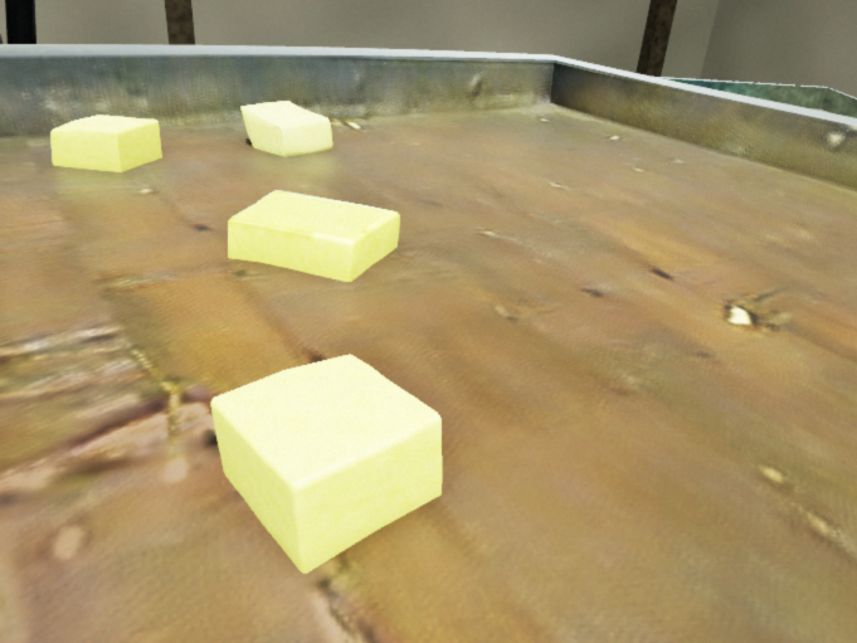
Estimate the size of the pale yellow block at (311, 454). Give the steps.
True size ≈ 4.0 cm
Endpoints: (241, 496), (412, 396)
Apparent size = √((412 - 241)² + (496 - 396)²) = 198 px
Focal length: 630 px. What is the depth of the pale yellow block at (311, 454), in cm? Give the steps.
Distance = focal length · true size / apparent size = 630 · 4.0 / 198 = 12.7 cm
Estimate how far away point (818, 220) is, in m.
0.34
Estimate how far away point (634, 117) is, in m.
0.48
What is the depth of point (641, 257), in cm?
27.4
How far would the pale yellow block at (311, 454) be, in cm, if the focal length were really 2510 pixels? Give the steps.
Distance = focal length · true size / apparent size = 2510 · 4.0 / 198 = 50.7 cm
